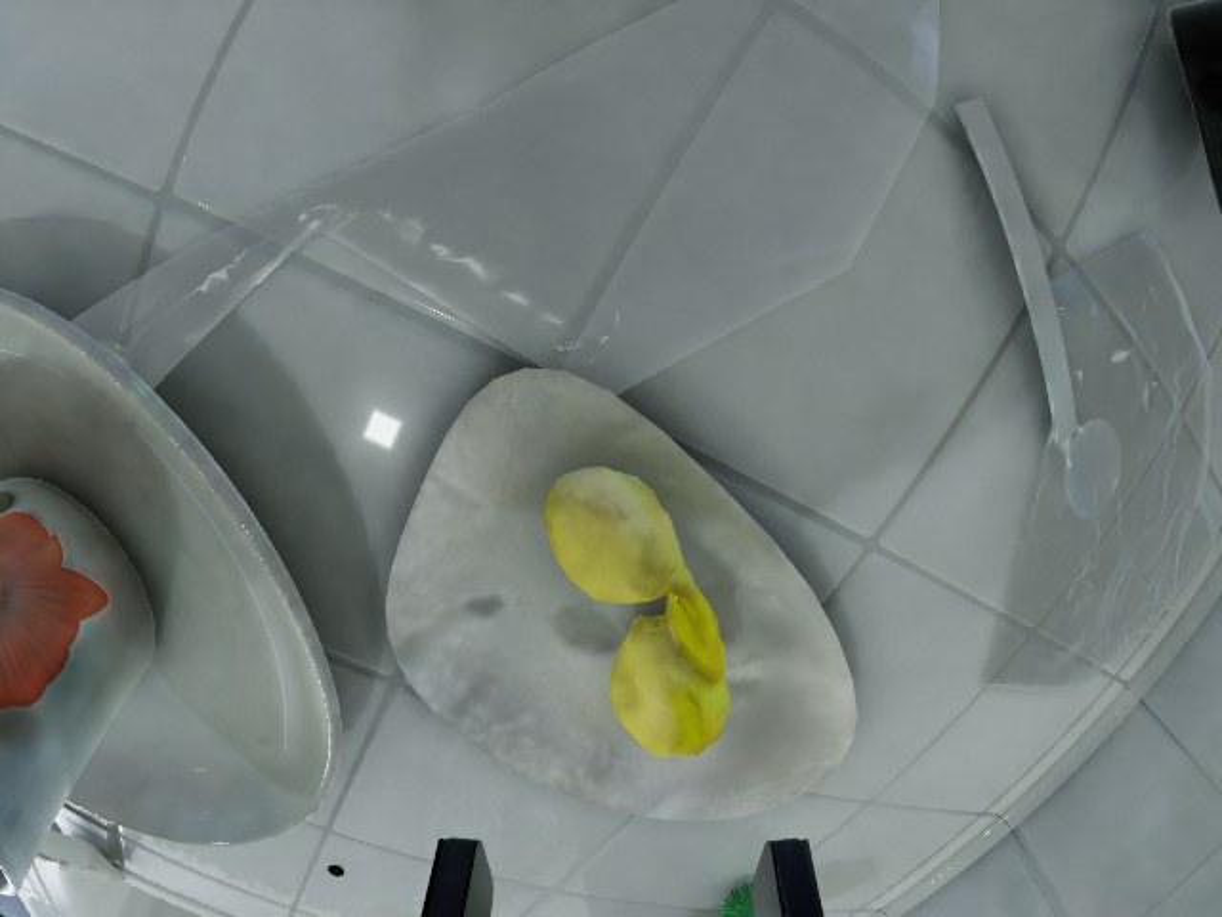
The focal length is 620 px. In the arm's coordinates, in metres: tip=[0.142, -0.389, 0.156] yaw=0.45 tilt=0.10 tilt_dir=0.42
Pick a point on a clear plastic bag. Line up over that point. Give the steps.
Clear plastic bag: at (1125, 549)
Where the gripper would land: (588, 603)
Offset right in the picture ≈ 0.214 m
Offset up in the picture ≈ -0.001 m
Picture right, in the arm's axes = (cos(yaw), sin(yaw)) = (cos(0.45), sin(0.45)) = (0.900, 0.435)
Picture up, in the arm's axes = (-sin(yaw), cos(yaw)) = (-0.435, 0.900)
Move = offset right × picture right + offset up × picture up = 0.214 × (0.900, 0.435) + (-0.001) × (-0.435, 0.900) = (0.193, 0.092) m
Goal = tip + move = (0.142, -0.389) + (0.193, 0.092) = (0.335, -0.297) m
Distance to move = √(0.193² + 0.092²) = 0.214 m
Lined up already (within 0.02 m)? 0.214 ≥ 0.02, so no
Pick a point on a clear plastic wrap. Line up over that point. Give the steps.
Clear plastic wrap: at (566, 266)
Where the gripper would land: (588, 603)
Offset right in the picture ≈ -0.003 m
Offset up in the picture ≈ 0.093 m
Picture right, in the arm's axes = (cos(yaw), sin(yaw)) = (cos(0.45), sin(0.45)) = (0.900, 0.435)
Picture up, in the arm's axes = (-sin(yaw), cos(yaw)) = (-0.435, 0.900)
Move = offset right × picture right + offset up × picture up = -0.003 × (0.900, 0.435) + 0.093 × (-0.435, 0.900) = (-0.043, 0.082) m
Goal = tip + move = (0.142, -0.389) + (-0.043, 0.082) = (0.099, -0.307) m
Distance to move = √((-0.043)² + 0.082²) = 0.093 m
Lined up already (within 0.02 m)? 0.093 ≥ 0.02, so no
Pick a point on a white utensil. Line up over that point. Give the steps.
White utensil: at (1054, 383)
Where the gripper would land: (588, 603)
Offset right in the picture ≈ 0.137 m
Offset up in the picture ≈ 0.068 m
Picture right, in the arm's axes = (cos(yaw), sin(yaw)) = (cos(0.45), sin(0.45)) = (0.900, 0.435)
Picture up, in the arm's axes = (-sin(yaw), cos(yaw)) = (-0.435, 0.900)
Move = offset right × picture right + offset up × picture up = 0.137 × (0.900, 0.435) + 0.068 × (-0.435, 0.900) = (0.094, 0.121) m
Goal = tip + move = (0.142, -0.389) + (0.094, 0.121) = (0.236, -0.268) m
Distance to move = √(0.094² + 0.121²) = 0.153 m
Lined up already (within 0.02 m)? 0.153 ≥ 0.02, so no
